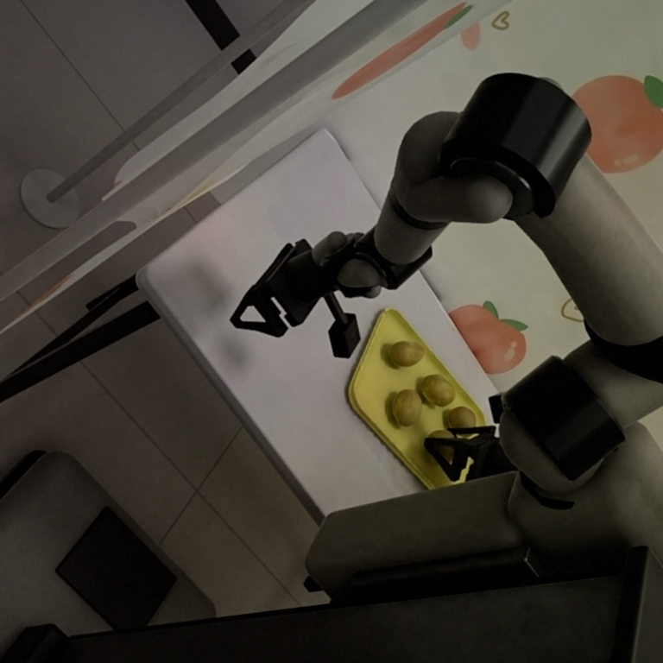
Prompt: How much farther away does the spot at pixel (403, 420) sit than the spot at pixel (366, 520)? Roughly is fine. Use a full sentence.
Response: With the spot at pixel (366, 520) set to zero depth, the spot at pixel (403, 420) sits at 0.3 meters.

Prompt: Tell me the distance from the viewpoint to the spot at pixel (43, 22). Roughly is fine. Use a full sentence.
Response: The estimated depth of the spot at pixel (43, 22) from the camera is 2.0 meters.

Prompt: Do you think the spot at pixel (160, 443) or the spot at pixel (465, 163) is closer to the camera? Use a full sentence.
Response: The nearer to the camera, of the spot at pixel (160, 443) and the spot at pixel (465, 163), is the spot at pixel (465, 163).

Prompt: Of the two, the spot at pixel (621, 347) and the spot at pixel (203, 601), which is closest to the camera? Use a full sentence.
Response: Of the spot at pixel (621, 347) and the spot at pixel (203, 601), nearest the camera position is the spot at pixel (621, 347).

